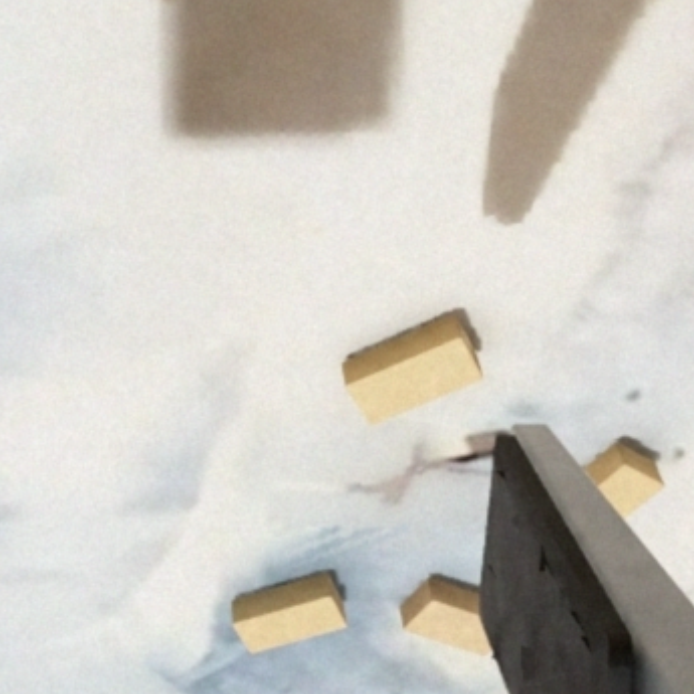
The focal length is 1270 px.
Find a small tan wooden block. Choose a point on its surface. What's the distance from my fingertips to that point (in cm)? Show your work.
Where the fingertips would meet: pixel (151, 526), depth: about 14.7 cm
Small tan wooden block: pixel (411, 381), depth: about 19.9 cm
Ahead = object depth - fingertip depth = 19.9 - 14.7 = 5.2 cm
Right of the fingertips: about 3.8 cm
Down from the fingertips: about -1.8 cm
Straight-line distance = sqrt(ahead^2 + right^2 + down^2) = sqrt(5.2^2 + 3.8^2 + (-1.8)^2) = 6.7 cm
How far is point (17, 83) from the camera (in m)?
0.169
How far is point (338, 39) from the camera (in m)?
0.166
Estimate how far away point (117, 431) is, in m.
0.213
